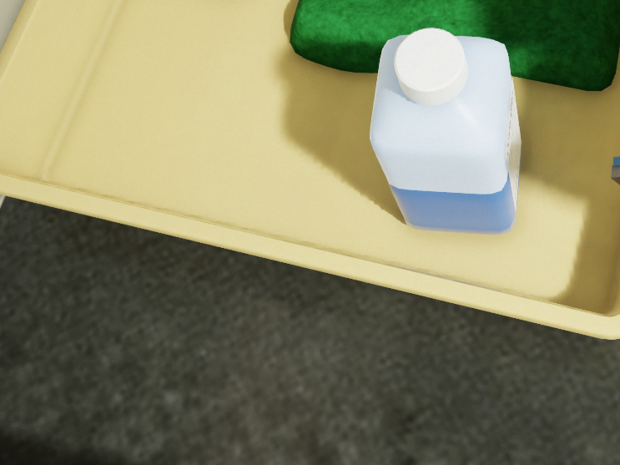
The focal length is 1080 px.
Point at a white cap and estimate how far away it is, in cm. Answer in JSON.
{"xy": [437, 52], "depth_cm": 50.1}
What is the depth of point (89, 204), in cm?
60.1
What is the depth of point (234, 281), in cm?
64.2
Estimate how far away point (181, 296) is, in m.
0.642
